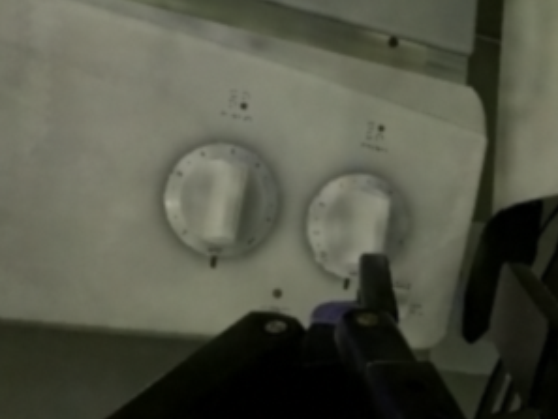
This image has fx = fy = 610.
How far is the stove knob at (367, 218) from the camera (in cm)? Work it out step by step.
Real span: about 5.6 cm
Endpoints: (308, 245), (403, 203)
Apparent span = sqrt((403 - 308)^2 + (245 - 203)^2) = 104 px
Distance from the camera = focal length * real span / apparent span = 610 * 5.6 / 104 = 32.8 cm
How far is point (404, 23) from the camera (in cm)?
35.5
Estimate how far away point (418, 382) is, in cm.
9.5
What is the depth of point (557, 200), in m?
0.411
